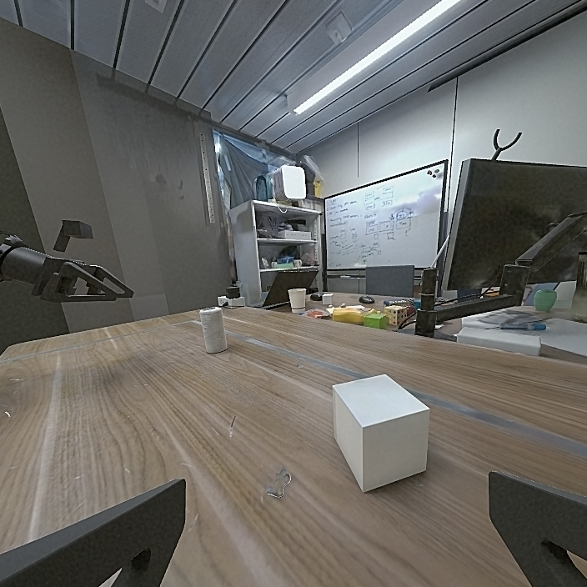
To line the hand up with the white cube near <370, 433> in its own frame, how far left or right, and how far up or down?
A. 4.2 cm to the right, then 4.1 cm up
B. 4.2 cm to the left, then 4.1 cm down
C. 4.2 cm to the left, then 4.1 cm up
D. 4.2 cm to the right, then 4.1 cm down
D.
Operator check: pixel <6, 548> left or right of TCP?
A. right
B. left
B.
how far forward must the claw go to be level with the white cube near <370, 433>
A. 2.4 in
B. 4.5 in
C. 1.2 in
B.
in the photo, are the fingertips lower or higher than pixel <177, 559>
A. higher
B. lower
A.
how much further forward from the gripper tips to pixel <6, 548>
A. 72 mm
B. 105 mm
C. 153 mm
B.
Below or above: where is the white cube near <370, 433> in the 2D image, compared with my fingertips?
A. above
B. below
A.
